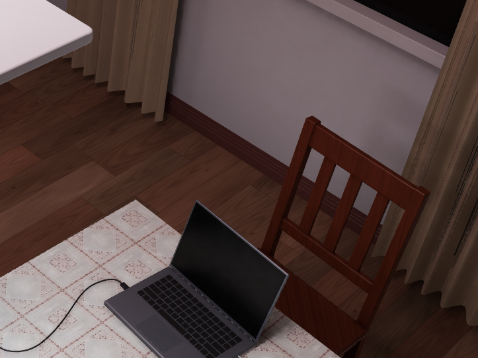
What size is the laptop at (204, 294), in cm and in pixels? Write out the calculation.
Physical size ≈ 35.2 cm
Endpoints: (153, 352), (251, 243)
Size in the image = √((251 − 153)² + (352 − 243)²) = 147 px
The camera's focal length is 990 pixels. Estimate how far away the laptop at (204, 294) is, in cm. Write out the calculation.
Distance = focal length × physical size / size in the image = 990 × 35.2 / 147 = 237.1 cm
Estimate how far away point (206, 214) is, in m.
2.472
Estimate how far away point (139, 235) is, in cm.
269.3
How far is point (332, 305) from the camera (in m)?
2.964
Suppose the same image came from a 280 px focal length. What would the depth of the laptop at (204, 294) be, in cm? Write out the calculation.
Distance = focal length × physical size / size in the image = 280 × 35.2 / 147 = 67.0 cm
